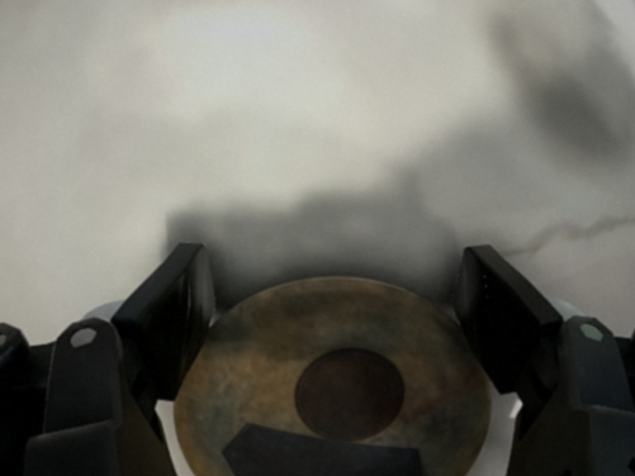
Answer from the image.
<question>Compute the norm of the vector from pixel column 102, row 167 to pixel column 167, row 81. Answer in centimetres. Tell me briefly.</question>
<answer>The straight-line distance between pixel column 102, row 167 and pixel column 167, row 81 is 3.7 centimeters.</answer>
<question>Estimate the camera's range to pixel column 614, row 206. Answer in centimetres. Tell me briefly.</question>
<answer>The distance between the lens and pixel column 614, row 206 is 9.0 centimeters.</answer>
<question>Next, the distance between pixel column 583, row 34 and pixel column 444, row 341. Answer in centimetres. Tell me briefly.</question>
<answer>Pixel column 444, row 341 lies at a distance from pixel column 583, row 34 of about 15.5 centimeters.</answer>
